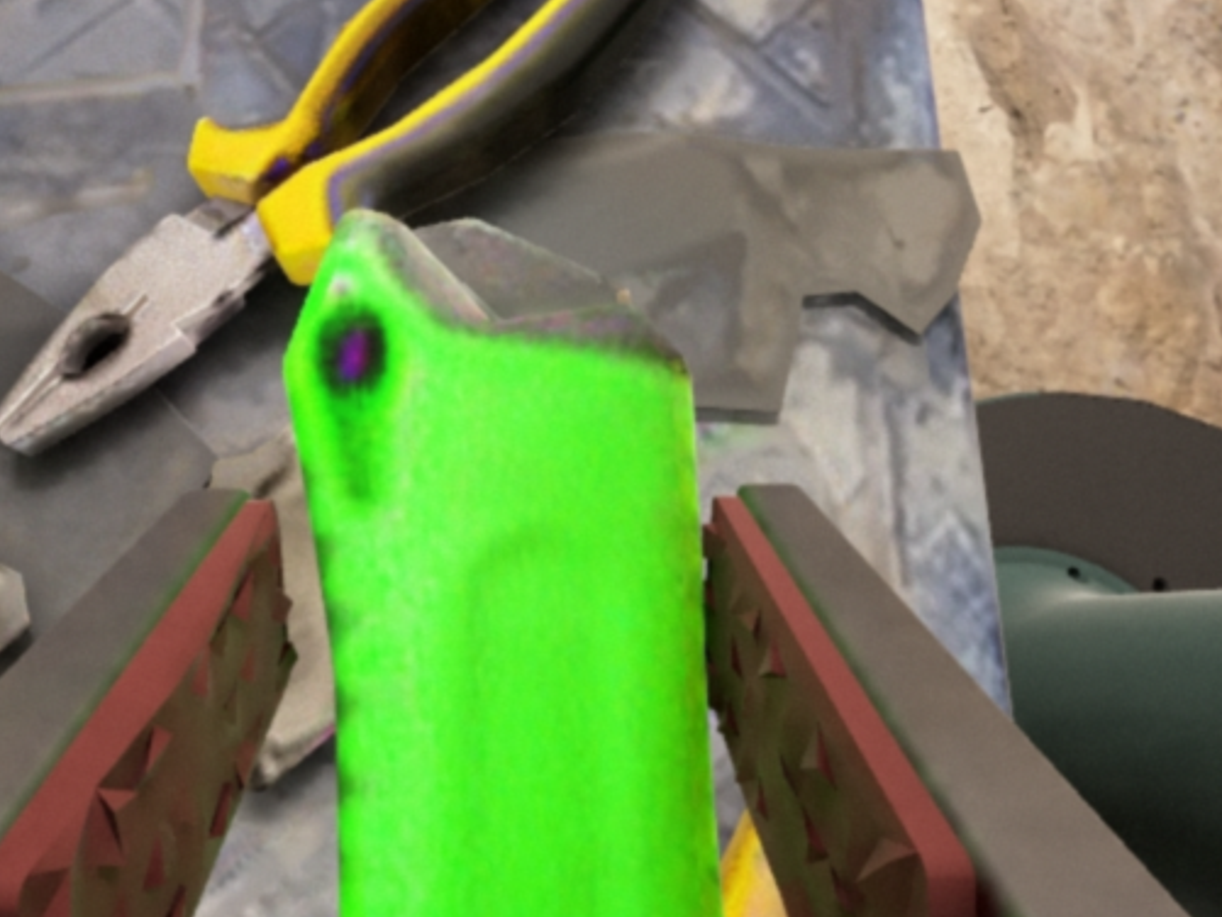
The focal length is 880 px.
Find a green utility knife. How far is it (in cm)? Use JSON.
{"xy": [503, 528], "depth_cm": 7.0}
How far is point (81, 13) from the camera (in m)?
0.213
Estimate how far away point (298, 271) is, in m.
0.186
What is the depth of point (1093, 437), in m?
0.636
